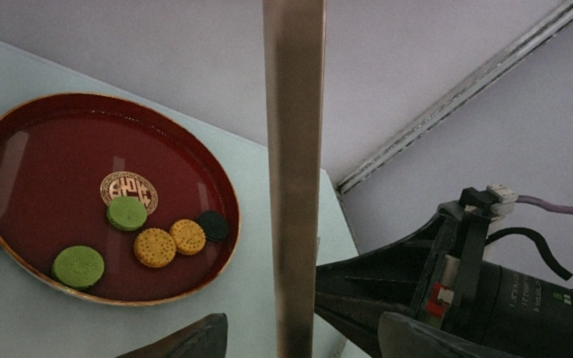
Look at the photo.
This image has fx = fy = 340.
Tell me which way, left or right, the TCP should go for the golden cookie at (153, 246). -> Left.
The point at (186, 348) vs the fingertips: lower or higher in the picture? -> Lower.
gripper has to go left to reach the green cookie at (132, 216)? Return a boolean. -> True
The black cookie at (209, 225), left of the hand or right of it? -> Left.
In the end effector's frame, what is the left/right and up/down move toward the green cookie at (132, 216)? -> 18.9 cm to the left; 15.1 cm down.
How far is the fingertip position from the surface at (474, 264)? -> 13.2 cm.
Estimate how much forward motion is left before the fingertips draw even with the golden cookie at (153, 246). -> 23.8 cm.
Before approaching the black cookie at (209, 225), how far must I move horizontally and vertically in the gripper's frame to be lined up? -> 11.3 cm to the left; 20.0 cm down.
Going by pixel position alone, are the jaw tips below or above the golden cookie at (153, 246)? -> Below.
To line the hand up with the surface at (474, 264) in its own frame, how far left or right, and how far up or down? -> 9.9 cm to the right; 4.9 cm down.
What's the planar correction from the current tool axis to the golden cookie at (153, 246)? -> 16.1 cm to the left; 17.6 cm down.
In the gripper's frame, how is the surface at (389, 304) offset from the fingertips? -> 4.9 cm to the right; 6.1 cm down; 5.5 cm forward.
